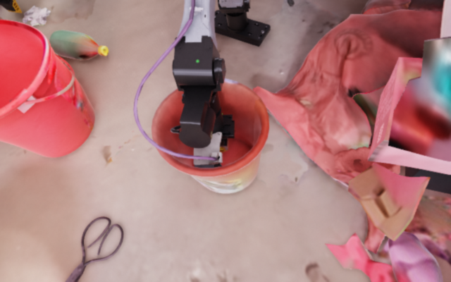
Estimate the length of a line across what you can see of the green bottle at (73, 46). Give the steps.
Physical size ≈ 8.5 cm
Endpoints: (72, 58), (76, 31)
Size in the image = √((76 - 72)² + (58 - 31)²) = 27 px
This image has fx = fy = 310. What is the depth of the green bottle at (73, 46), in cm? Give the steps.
Depth = focal length · physical size / size in the image = 310 · 8.5 / 27 = 97.6 cm
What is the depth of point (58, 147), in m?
0.830
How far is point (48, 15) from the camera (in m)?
1.186
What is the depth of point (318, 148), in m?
0.756
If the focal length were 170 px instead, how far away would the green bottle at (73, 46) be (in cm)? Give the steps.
Depth = focal length · physical size / size in the image = 170 · 8.5 / 27 = 53.5 cm
